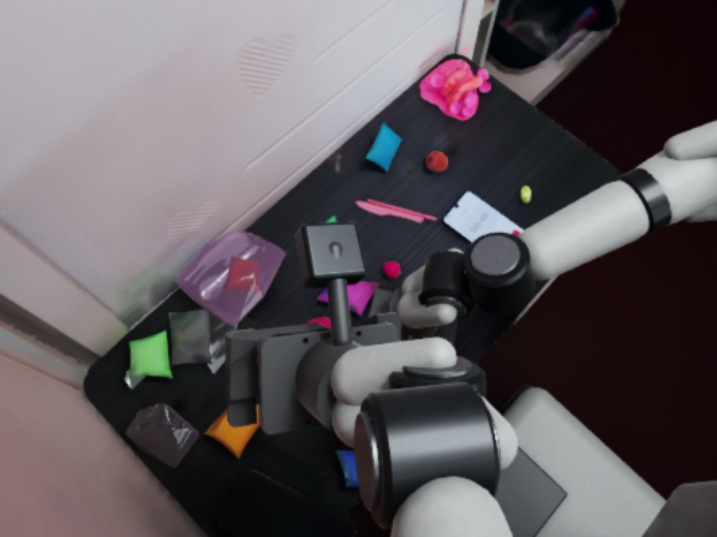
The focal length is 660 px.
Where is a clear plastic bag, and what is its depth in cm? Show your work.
Position in the image: (174, 432)
Opposite edges: (137, 414), (187, 452)
Apparent size = √((187 − 137)² + (452 − 414)²) = 63 px
Physical size ≈ 7.9 cm
Distance from the camera = focal length × physical size ÷ apparent size = 660 × 7.9 ÷ 63 = 82.8 cm
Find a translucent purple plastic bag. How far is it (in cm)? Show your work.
Position in the image: (213, 281)
Opposite edges: (203, 308), (262, 238)
Apparent size = √((262 − 203)² + (308 − 238)²) = 92 px
Physical size ≈ 12.5 cm
Distance from the camera = focal length × physical size ÷ apparent size = 660 × 12.5 ÷ 92 = 89.7 cm
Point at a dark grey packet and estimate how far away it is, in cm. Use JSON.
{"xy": [194, 334], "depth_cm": 90.1}
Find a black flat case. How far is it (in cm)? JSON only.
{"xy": [308, 533], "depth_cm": 80.8}
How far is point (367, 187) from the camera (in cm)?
102.1
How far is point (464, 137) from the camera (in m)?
1.067
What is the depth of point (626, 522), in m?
1.294
